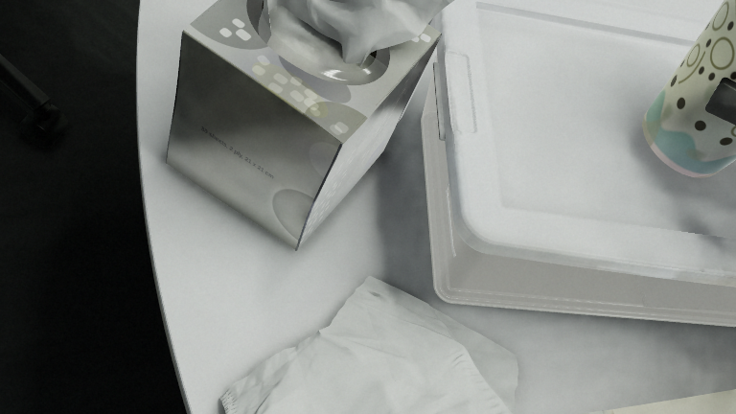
The chair at column 21, row 89 or the patterned tissue box at column 311, row 108: which one is farther away from the camera? chair
Which is at a greater distance from the camera, the surface at column 0, row 61 or the surface at column 607, row 338? surface at column 0, row 61
How far is the chair at column 21, row 89 away from the patterned tissue box at column 311, row 108? Answer in inches. Just the number. 38.9
closer one? the surface at column 356, row 301 / the surface at column 27, row 283 surface at column 356, row 301
What is the direct line distance between the surface at column 625, row 48 and the surface at column 27, row 283? Answer in inches. Just the number. 38.7
How far is the surface at column 453, row 314 from me, looking through this camera? Answer in inches. Just the number. 21.2
In this picture, how far from the camera is the surface at column 307, row 252? Answer in inches. Just the number. 21.0
